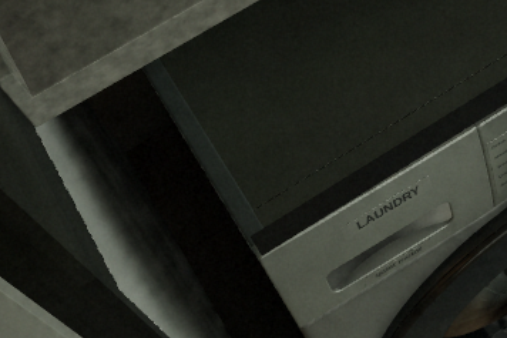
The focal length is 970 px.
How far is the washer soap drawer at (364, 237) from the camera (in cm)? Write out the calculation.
Real span ≈ 23.0 cm
Edge pixels: (275, 287), (487, 170)
Apparent span = √((487 - 275)² + (287 - 170)²) = 242 px
Distance from the camera = focal length · real span / apparent span = 970 · 23.0 / 242 = 92.2 cm
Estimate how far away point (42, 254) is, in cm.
65.6
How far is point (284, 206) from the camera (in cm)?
87.1
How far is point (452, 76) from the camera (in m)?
0.905
